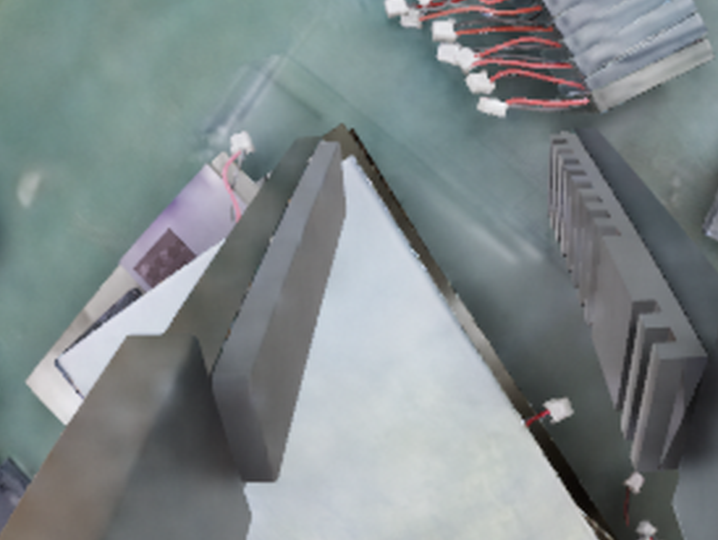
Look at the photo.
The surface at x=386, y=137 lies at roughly 15.4 cm from the camera.
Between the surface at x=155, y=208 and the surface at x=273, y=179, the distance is 9.0 cm.
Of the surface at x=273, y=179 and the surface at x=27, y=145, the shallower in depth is the surface at x=273, y=179.
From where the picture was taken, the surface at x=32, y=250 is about 16.5 cm away.
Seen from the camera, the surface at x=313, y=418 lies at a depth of 13.3 cm.
